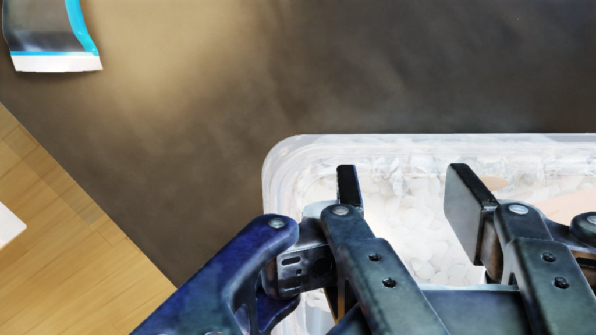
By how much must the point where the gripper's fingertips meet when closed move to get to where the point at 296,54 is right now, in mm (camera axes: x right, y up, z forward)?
(-41, 71, 73)

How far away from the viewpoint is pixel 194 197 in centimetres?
27.8

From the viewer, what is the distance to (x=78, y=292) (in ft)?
4.05

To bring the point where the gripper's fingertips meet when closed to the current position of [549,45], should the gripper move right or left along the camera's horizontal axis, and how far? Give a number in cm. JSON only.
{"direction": "right", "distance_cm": 9.6}

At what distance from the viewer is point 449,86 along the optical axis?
24.3 cm

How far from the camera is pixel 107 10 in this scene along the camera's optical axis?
0.781ft

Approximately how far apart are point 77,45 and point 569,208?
0.27 m

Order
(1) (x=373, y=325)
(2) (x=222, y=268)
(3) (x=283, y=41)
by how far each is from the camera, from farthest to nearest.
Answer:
(3) (x=283, y=41) → (2) (x=222, y=268) → (1) (x=373, y=325)

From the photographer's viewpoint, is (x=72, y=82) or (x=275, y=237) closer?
(x=275, y=237)

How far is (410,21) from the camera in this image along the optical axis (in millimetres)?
231

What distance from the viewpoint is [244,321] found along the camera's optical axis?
0.341ft

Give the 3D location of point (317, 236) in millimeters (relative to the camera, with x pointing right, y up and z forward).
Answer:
(6, -20, 121)

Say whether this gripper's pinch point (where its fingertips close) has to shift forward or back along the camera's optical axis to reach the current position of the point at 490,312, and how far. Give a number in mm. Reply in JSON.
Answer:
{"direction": "back", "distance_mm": 82}

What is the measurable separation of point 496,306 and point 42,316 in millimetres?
1491

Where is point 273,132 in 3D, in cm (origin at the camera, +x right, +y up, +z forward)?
(-1.5, 2.1, 25.9)

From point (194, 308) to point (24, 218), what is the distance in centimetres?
129.0

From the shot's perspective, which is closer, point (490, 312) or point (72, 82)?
point (490, 312)

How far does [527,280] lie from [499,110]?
0.604 feet

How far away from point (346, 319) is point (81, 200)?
3.901 ft

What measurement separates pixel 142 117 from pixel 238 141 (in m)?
0.06

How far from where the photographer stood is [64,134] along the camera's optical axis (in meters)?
0.27

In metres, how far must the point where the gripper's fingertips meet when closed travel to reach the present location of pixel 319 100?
0.10

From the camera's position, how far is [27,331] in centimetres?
129.9

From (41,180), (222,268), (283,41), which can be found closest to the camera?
(222,268)

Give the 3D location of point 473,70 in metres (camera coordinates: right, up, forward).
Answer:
(0.098, 0.055, 0.239)

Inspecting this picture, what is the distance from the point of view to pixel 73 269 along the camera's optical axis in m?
1.21

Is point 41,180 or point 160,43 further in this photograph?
point 41,180
